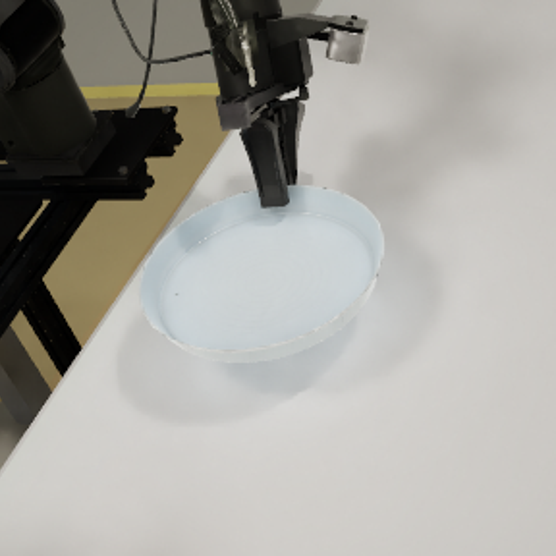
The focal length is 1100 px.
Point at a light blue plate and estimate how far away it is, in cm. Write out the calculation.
Position in the image: (263, 269)
Opposite edges: (143, 314), (383, 234)
Span in the image = √((383 − 143)² + (314 − 234)²) = 253 px
Actual span ≈ 18.0 cm
Depth = focal length × actual span / span in the image = 1100 × 18.0 / 253 = 78.3 cm
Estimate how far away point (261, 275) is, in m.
0.799
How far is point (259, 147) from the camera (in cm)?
81.7
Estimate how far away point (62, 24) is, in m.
1.055
